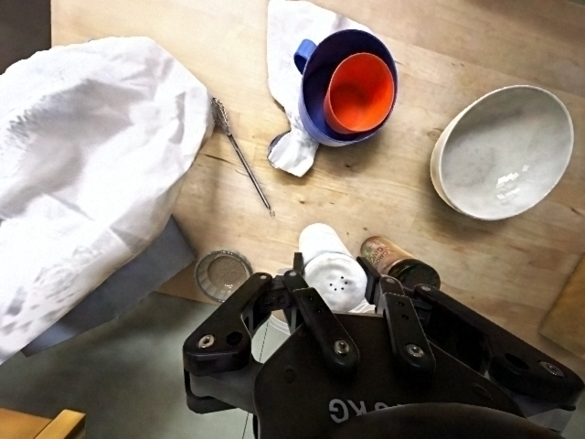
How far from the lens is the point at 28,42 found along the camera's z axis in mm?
338

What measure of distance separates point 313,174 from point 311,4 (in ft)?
0.653

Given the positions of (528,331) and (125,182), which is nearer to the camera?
(125,182)

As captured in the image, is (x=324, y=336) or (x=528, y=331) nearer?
(x=324, y=336)

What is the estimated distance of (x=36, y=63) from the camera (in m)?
0.140

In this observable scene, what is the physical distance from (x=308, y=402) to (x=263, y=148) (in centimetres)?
25.8

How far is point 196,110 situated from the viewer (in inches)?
8.26

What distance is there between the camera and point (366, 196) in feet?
0.869

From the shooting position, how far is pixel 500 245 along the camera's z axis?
277mm

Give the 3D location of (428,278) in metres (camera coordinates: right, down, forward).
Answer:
(0.137, 0.060, 0.179)

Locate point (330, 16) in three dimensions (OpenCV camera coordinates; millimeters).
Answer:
(45, -242, 211)

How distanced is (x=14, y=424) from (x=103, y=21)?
1.283 ft

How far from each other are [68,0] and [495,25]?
1.747ft

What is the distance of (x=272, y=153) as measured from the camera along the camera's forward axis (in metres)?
0.226

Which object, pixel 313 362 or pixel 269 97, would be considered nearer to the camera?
pixel 313 362

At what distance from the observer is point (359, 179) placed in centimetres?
26.0

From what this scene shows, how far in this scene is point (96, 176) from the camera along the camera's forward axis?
162 mm
